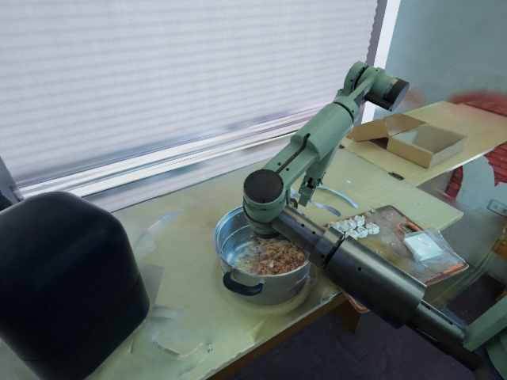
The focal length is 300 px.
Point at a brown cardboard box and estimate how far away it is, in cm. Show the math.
Pixel: (407, 146)
Endpoints: (395, 135), (453, 154)
Size in the image = sqrt((453 - 395)^2 + (154 - 135)^2) = 61 px
True size: about 26.5 cm
Distance = focal length * true size / size in the image = 300 * 26.5 / 61 = 130.3 cm
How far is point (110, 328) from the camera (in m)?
0.616
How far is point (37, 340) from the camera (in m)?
0.493
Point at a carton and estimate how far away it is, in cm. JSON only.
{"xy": [383, 132], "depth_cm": 141.4}
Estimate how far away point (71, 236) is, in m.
0.519
